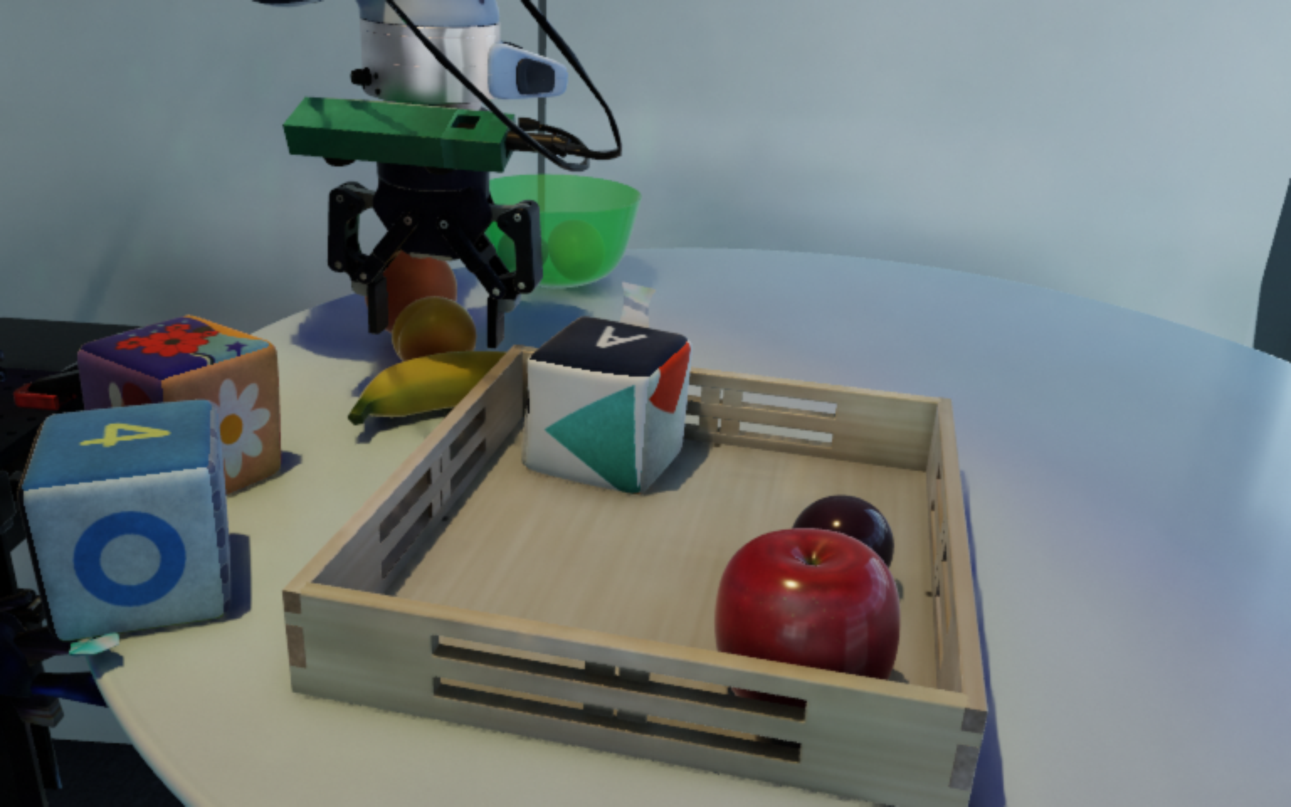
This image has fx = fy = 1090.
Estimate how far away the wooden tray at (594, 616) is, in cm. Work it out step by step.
Real span ≈ 27.9 cm
Edge pixels: (368, 497), (976, 612)
Span in pixels = √((976 - 368)² + (612 - 497)²) = 619 px
Distance = focal length · real span / span in pixels = 1090 · 27.9 / 619 = 49.1 cm
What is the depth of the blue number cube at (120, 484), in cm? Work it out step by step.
Real span ≈ 10.5 cm
Edge pixels: (112, 406), (135, 630)
Span in pixels = √((135 - 112)² + (630 - 406)²) = 225 px
Distance = focal length · real span / span in pixels = 1090 · 10.5 / 225 = 50.9 cm
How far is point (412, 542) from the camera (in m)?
0.56
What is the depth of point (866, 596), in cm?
42.2
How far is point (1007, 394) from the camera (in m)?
0.81
